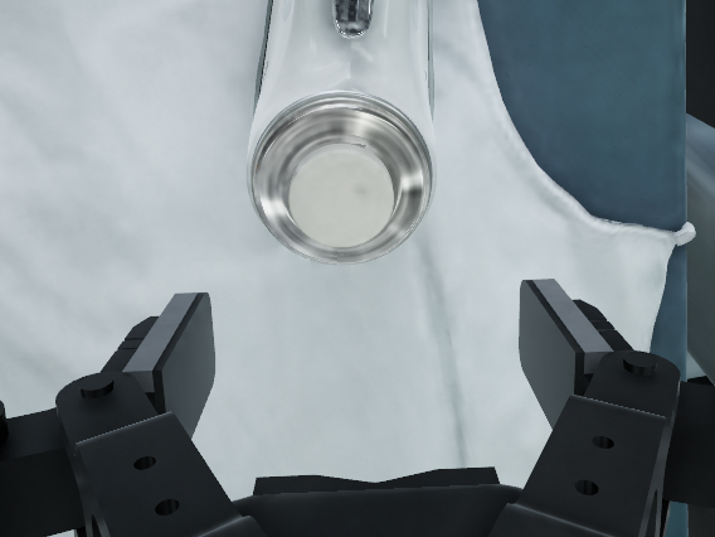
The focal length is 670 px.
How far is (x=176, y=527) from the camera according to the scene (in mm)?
74

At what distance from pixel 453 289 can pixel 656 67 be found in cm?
13.4

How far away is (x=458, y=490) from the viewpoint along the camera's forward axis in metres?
0.09

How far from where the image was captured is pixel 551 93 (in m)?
0.28

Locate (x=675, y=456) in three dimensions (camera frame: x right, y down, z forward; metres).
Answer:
(0.049, 0.028, 0.107)

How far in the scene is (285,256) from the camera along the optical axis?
0.31 metres

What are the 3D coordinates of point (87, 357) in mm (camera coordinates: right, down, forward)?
(-130, 40, 337)

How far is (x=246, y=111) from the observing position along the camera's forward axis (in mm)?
280

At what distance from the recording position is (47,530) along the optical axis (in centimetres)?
10.9

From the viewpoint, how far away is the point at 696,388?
11.2cm

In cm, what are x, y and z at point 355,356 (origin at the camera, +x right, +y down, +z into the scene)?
(0.0, 4.0, 33.9)

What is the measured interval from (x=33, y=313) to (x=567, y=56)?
271 mm

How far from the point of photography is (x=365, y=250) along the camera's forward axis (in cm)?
20.4

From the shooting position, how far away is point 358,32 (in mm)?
175
